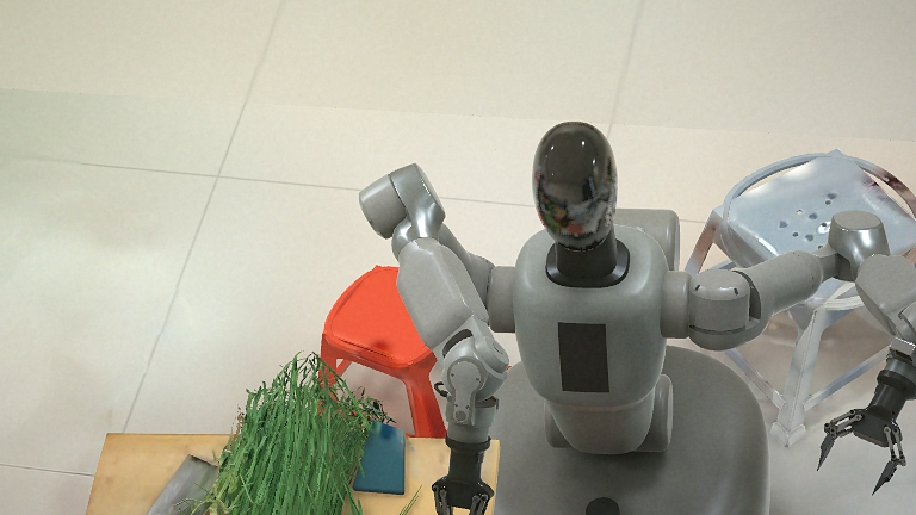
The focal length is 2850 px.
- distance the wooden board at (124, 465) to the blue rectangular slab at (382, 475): 0.4 m
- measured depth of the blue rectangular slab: 4.5 m
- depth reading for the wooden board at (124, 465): 4.6 m
